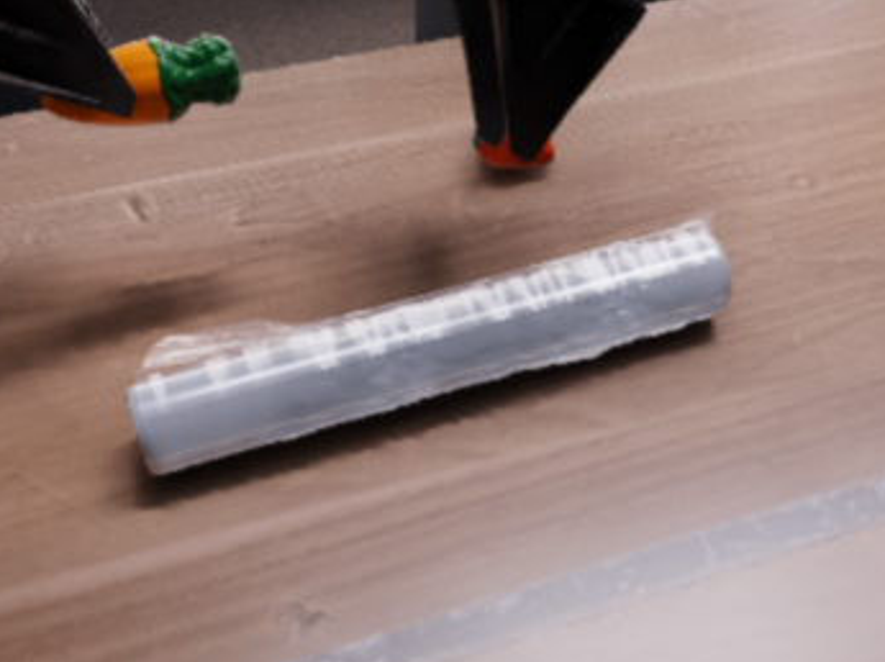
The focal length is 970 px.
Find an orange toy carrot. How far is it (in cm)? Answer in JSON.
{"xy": [175, 78], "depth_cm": 45.8}
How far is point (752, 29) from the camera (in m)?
0.73
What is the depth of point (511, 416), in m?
0.48
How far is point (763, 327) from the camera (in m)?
0.52
